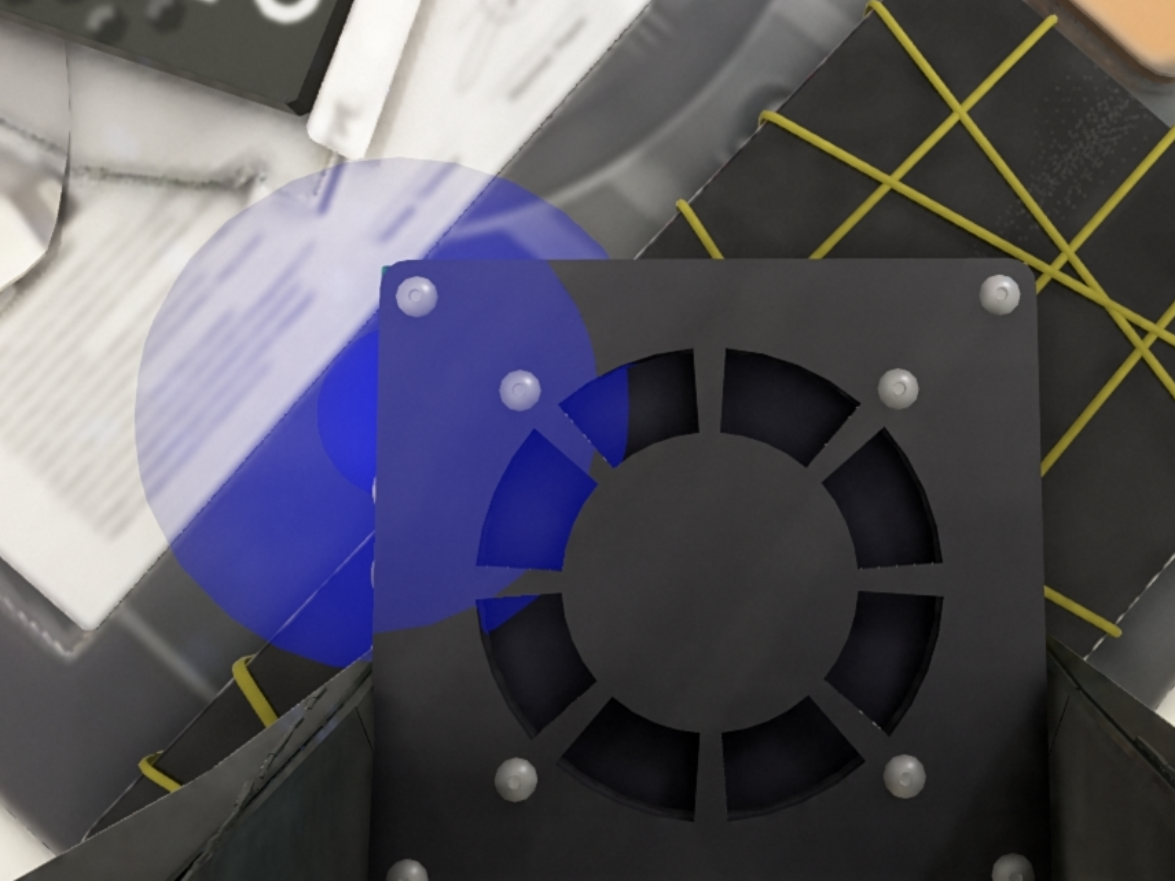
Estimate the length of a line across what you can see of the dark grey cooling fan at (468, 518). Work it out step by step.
True span ≈ 8.3 cm
Endpoints: (155, 518), (1043, 518)
Apparent span = 1043 - 155 = 888 px
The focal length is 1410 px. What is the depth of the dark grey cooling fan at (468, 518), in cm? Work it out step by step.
Distance = focal length * true span / apparent span = 1410 * 8.3 / 888 = 13.2 cm
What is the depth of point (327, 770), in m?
0.117
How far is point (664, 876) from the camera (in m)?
0.130
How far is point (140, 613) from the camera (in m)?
0.180
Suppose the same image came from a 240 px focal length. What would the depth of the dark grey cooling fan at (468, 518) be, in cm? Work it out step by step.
Distance = focal length * true span / apparent span = 240 * 8.3 / 888 = 2.2 cm
